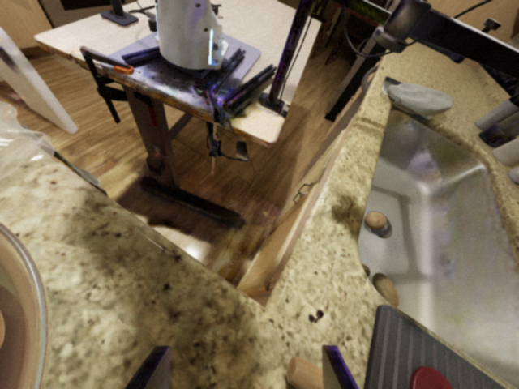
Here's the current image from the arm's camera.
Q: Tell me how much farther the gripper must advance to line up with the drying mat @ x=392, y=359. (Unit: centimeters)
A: 14 cm
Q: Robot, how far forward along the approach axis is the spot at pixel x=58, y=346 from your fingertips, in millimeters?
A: 78 mm
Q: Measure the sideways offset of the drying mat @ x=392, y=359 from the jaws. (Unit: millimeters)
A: 182 mm right
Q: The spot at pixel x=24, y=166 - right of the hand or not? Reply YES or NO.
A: NO
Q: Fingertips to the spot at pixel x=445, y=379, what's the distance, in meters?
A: 0.32 m
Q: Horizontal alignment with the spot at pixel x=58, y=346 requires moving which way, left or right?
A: left
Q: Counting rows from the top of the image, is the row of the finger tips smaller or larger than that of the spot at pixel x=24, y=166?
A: larger
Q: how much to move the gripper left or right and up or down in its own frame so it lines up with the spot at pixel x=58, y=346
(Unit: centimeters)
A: 19 cm left and 6 cm down
